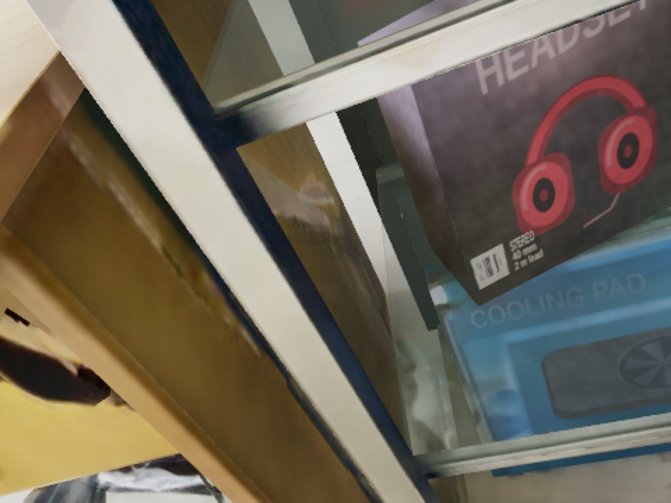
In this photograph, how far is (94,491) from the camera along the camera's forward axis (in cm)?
96.7

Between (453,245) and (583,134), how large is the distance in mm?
120

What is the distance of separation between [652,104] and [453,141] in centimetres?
15.3

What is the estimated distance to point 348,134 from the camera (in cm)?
65.7

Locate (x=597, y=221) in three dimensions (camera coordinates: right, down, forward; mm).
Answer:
(208, -24, 473)

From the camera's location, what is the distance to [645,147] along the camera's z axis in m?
0.445

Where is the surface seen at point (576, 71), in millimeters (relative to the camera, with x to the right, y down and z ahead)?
(157, -117, 388)

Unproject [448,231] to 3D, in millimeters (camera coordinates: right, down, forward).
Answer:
(87, -16, 452)

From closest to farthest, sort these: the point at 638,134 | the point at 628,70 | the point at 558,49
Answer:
1. the point at 558,49
2. the point at 628,70
3. the point at 638,134

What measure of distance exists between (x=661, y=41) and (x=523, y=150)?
4.33 inches

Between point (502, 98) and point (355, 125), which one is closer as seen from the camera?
point (502, 98)

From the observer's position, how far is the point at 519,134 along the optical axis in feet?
1.316

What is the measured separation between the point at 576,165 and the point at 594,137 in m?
0.022

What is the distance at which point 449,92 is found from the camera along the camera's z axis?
36.5 cm

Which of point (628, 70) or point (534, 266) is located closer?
point (628, 70)

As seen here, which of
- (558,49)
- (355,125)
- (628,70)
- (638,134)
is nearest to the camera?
(558,49)

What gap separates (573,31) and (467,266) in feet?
0.583

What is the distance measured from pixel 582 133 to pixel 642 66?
55 millimetres

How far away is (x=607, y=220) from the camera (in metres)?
0.476

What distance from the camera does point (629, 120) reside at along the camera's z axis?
0.425m

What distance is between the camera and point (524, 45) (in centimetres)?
36.4

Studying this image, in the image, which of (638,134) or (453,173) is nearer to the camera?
(453,173)

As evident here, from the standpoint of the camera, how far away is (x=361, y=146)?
66.7cm
